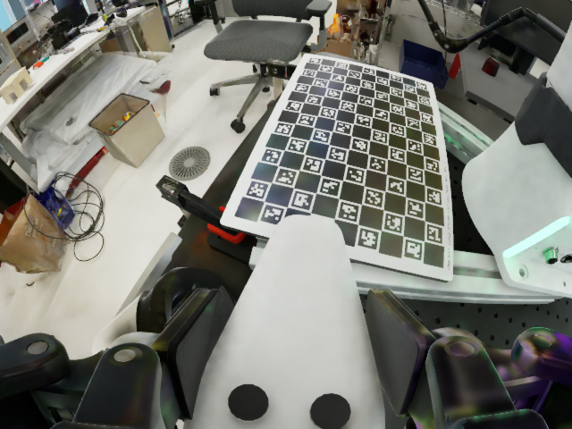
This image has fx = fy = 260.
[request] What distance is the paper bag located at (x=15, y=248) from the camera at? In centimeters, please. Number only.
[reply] 68.8
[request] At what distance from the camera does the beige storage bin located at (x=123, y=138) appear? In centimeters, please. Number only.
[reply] 111.7
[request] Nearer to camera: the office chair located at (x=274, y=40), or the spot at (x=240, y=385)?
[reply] spot at (x=240, y=385)
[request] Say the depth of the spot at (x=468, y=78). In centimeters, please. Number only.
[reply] 67.0
